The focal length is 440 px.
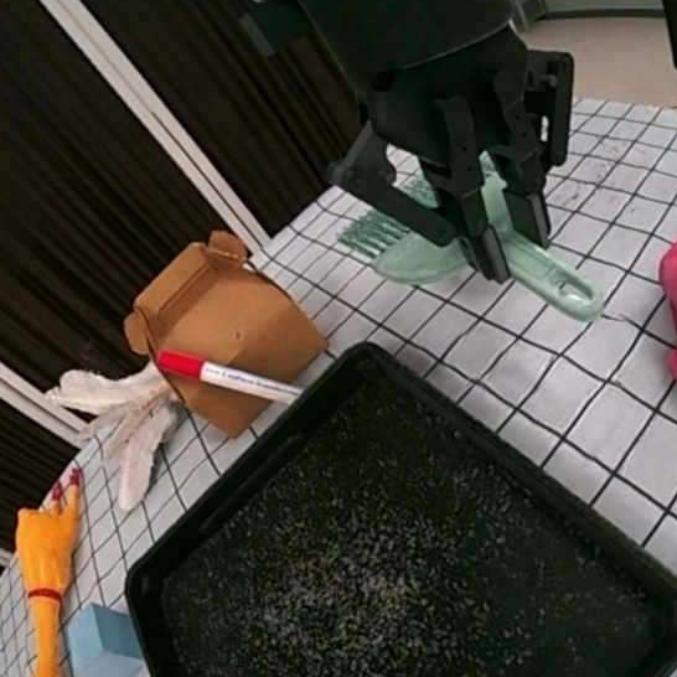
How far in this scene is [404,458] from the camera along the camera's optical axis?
0.893 feet

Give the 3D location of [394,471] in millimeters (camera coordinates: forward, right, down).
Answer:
(270, 36, 86)

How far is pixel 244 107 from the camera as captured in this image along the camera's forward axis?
71.8 cm

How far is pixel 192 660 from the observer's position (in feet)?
0.81

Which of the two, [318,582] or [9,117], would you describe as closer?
[318,582]

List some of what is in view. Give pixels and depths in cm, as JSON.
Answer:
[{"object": "black tray", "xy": [448, 672], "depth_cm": 17.3}, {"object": "orange rubber chicken", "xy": [51, 575], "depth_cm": 35.4}, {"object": "light blue cube", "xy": [114, 641], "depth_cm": 25.6}]

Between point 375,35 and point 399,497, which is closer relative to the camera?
point 375,35

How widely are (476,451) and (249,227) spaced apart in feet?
2.23

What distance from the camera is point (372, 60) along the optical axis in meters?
0.13

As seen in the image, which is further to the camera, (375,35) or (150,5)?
(150,5)

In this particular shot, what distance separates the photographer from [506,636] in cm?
17.1

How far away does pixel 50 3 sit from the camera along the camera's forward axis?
0.45 m

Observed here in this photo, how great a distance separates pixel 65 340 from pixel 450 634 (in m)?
0.74

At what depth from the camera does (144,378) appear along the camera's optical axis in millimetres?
426

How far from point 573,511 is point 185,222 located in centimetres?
75.0

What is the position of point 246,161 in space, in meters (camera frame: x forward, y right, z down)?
(0.764, -0.175, -0.332)

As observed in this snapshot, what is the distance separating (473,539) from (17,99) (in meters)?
0.81

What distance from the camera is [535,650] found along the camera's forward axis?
16.0 centimetres
